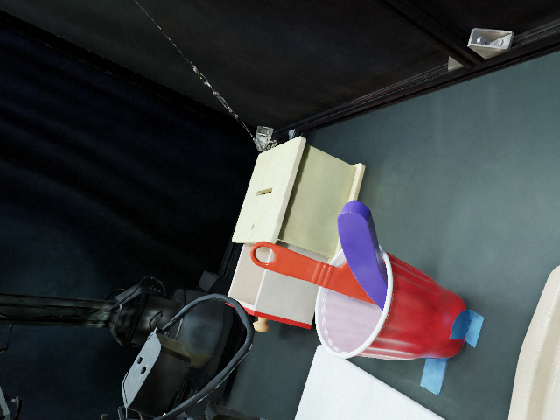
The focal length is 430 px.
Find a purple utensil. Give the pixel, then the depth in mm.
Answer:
(366, 273), 339 mm

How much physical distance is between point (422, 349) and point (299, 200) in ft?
0.889

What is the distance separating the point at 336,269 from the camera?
1.271 feet

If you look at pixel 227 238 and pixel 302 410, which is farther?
pixel 227 238

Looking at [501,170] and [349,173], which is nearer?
[501,170]

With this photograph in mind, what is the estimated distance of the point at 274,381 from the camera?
0.630 metres

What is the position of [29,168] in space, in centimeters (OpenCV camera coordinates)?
(-47.1, -7.8, 82.4)

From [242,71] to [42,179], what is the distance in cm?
44.8

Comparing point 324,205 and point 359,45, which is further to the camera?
point 324,205

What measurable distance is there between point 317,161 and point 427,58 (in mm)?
187

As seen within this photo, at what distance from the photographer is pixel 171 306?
2.499ft

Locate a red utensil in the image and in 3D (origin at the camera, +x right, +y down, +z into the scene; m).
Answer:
(330, 278), at (0.046, 0.063, 0.388)

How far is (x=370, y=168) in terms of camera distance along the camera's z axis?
59.4 cm

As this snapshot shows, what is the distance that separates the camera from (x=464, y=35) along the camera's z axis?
427mm

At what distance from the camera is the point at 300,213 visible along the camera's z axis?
1.851 feet

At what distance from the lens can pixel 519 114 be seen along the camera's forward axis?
0.398 meters

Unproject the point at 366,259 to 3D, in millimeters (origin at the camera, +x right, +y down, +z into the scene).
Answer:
(67, 38, 328)

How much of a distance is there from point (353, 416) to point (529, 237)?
0.844 ft

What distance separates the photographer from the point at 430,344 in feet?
1.119
